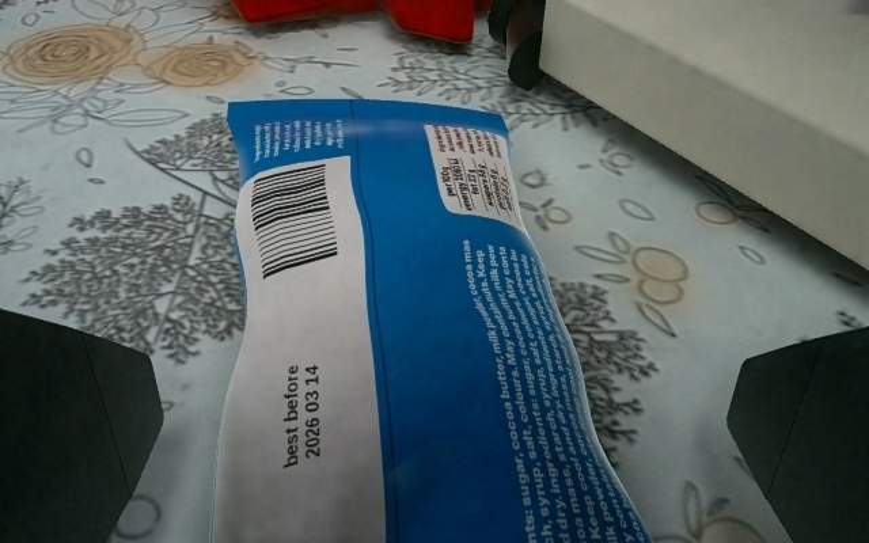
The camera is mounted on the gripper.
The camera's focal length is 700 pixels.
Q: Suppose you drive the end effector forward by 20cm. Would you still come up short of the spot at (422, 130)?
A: No.
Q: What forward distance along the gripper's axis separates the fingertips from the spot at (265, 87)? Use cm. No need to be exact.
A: Around 12cm to go.
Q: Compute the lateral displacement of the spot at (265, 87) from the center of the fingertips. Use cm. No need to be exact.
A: Just about 5cm left.
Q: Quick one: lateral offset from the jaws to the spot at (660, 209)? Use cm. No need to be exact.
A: Around 5cm right.
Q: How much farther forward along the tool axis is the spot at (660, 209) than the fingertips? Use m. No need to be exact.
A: The spot at (660, 209) is 0.07m ahead.
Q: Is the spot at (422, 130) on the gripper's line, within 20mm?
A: Yes.
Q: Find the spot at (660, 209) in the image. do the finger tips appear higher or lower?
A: In the image, the finger tips appear lower than the spot at (660, 209).
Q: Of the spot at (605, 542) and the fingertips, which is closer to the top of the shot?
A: The fingertips are closer to the top edge than the spot at (605, 542).
